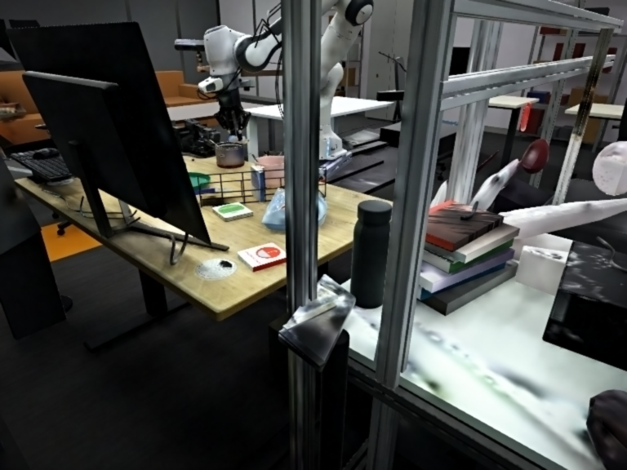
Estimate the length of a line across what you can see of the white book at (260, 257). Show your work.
Real span ~ 10.2 cm
Edge pixels: (243, 262), (283, 251)
Span in pixels = sqrt((283 - 243)**2 + (262 - 251)**2) = 41 px
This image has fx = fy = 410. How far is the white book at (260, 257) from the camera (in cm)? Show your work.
Depth = focal length * real span / span in pixels = 410 * 10.2 / 41 = 102.0 cm
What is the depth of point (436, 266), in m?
0.859
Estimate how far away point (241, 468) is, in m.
1.257
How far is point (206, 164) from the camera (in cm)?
172.0
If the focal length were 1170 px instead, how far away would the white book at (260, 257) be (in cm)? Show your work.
Depth = focal length * real span / span in pixels = 1170 * 10.2 / 41 = 291.1 cm
